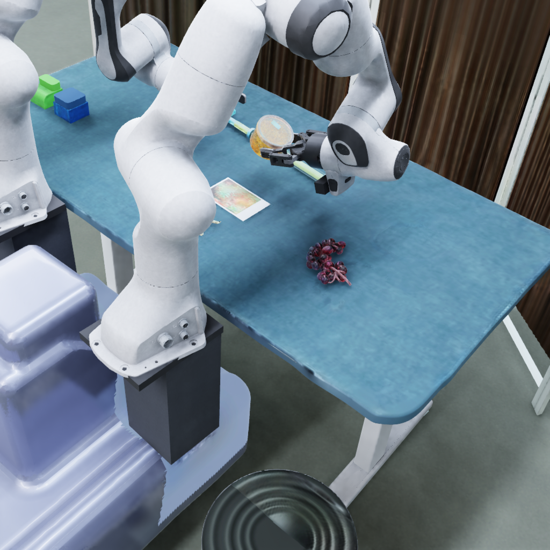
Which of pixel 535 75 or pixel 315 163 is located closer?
pixel 315 163

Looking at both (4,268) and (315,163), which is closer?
(4,268)

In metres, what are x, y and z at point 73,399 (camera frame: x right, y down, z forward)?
(-0.411, 0.254, 1.512)

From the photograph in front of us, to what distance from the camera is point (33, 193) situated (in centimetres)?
156.4

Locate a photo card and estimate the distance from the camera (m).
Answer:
(241, 201), 1.693 m

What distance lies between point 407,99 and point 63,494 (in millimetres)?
1557

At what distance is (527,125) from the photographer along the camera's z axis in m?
2.180

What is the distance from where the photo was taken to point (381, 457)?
2.043m

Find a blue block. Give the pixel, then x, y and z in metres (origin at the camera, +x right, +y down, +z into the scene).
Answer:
[67,102], at (-0.518, -0.430, 1.849)

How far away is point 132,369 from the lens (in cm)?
129.8

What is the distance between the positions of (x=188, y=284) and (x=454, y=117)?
133.8cm

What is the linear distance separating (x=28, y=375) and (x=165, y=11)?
1.580m

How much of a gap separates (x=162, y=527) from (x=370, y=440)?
0.569 m

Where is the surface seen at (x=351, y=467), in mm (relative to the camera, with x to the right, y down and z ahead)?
(208, 525, 2020)

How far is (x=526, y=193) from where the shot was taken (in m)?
2.239

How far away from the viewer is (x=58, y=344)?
4.629ft

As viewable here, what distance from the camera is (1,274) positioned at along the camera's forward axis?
1.432 m

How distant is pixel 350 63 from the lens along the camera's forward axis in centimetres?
120.3

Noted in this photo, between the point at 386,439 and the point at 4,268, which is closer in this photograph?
the point at 4,268
